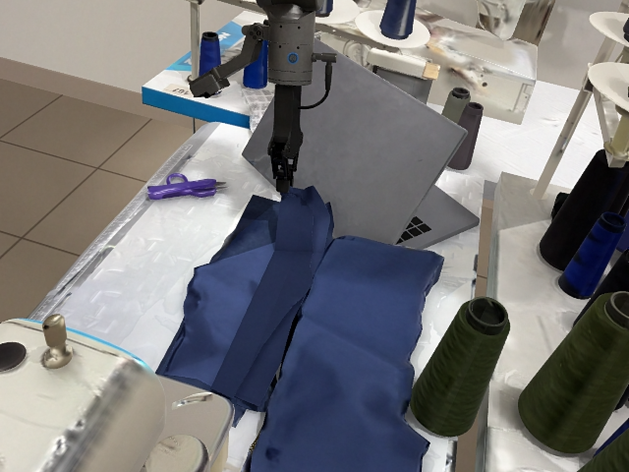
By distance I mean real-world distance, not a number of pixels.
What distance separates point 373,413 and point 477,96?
2.557 ft

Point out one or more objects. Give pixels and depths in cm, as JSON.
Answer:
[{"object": "olive green thread cone", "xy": [456, 368], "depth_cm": 53.1}, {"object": "navy thread cone", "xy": [399, 20], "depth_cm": 90.7}, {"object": "thread stand", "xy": [601, 73], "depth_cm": 57.0}]

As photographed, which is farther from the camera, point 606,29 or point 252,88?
point 252,88

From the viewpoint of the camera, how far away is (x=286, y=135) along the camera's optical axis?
2.415 ft

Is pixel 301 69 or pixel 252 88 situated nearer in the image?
pixel 301 69

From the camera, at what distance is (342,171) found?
0.806 m

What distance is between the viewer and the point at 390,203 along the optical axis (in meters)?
0.750

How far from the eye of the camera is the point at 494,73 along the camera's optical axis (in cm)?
110.8

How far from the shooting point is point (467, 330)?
0.506 meters

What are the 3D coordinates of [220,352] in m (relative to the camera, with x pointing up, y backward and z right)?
(-0.131, -0.645, -0.106)

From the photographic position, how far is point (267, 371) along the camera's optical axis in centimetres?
62.0

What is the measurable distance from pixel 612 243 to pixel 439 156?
0.226 metres

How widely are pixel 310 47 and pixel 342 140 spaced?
0.497ft

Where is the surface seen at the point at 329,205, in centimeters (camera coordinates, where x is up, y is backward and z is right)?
(4.4, -80.6, 2.1)

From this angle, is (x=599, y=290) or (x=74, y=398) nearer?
(x=74, y=398)

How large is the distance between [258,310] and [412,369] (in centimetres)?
19.4

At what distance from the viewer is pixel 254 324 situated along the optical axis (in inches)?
26.53

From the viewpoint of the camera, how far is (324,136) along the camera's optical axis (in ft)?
2.737
